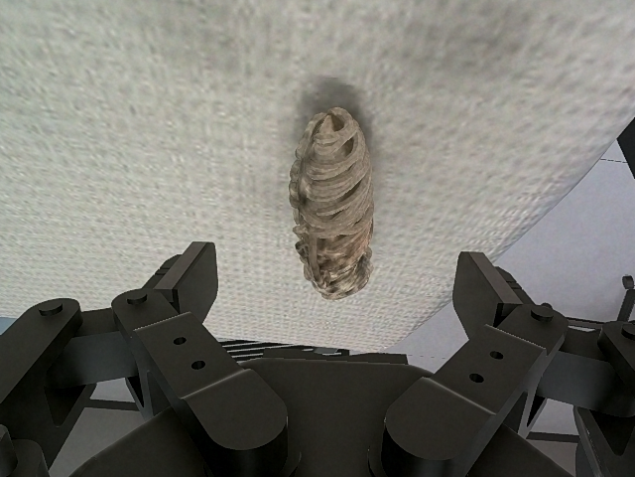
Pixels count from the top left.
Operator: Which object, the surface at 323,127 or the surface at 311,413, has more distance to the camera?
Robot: surface at 323,127
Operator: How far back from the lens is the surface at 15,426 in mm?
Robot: 78
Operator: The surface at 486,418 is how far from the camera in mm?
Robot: 63
